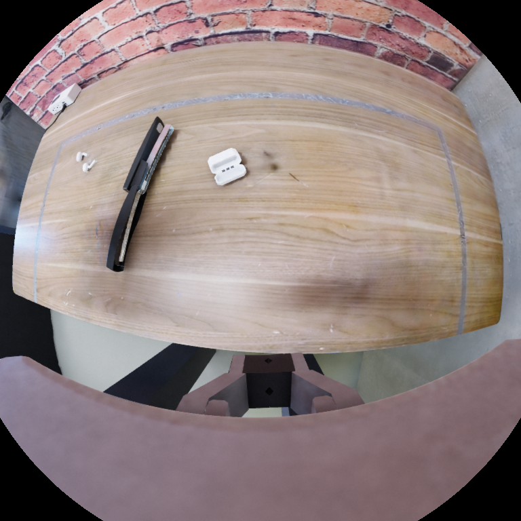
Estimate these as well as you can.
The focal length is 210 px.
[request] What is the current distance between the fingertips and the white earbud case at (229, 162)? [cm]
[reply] 30.8cm
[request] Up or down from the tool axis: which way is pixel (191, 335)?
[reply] down
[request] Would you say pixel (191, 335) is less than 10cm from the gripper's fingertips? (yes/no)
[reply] no
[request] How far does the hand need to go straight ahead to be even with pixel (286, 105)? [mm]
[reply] 257mm
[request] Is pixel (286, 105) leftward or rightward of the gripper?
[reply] right
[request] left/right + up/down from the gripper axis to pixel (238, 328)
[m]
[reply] 0.039m left, 0.067m down
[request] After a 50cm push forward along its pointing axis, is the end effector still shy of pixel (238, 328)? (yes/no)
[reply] no
